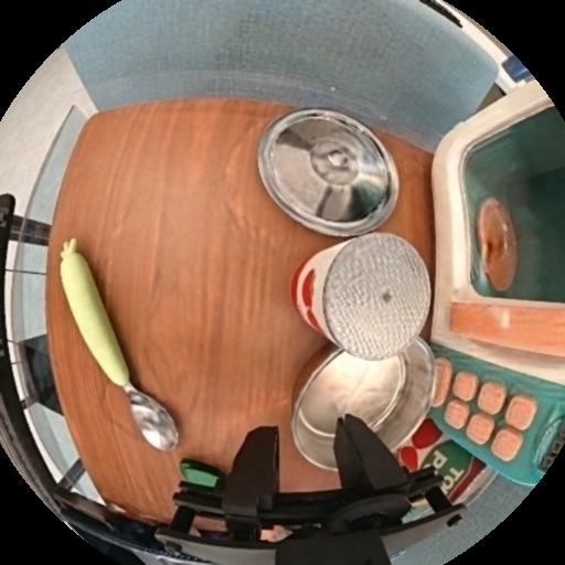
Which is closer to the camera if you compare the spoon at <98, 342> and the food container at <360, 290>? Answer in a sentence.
Checking the spoon at <98, 342> against the food container at <360, 290>, the one with less depth is the food container.
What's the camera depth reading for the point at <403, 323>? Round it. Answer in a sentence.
The distance between the lens and the point at <403, 323> is 7 cm.
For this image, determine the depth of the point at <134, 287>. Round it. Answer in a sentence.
The point at <134, 287> lies at roughly 11 cm from the camera.
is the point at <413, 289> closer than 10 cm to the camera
yes
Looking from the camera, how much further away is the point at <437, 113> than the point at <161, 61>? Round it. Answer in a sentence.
The distance from the camera to the point at <437, 113> exceeds that to the point at <161, 61> by 5 cm.
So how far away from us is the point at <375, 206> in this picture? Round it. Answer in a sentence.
Looking through the camera, the point at <375, 206> is about 13 cm away.
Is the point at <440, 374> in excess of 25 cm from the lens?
no
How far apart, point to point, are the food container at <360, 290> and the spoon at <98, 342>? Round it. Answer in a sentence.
The actual distance between the food container at <360, 290> and the spoon at <98, 342> is close to 14 cm.
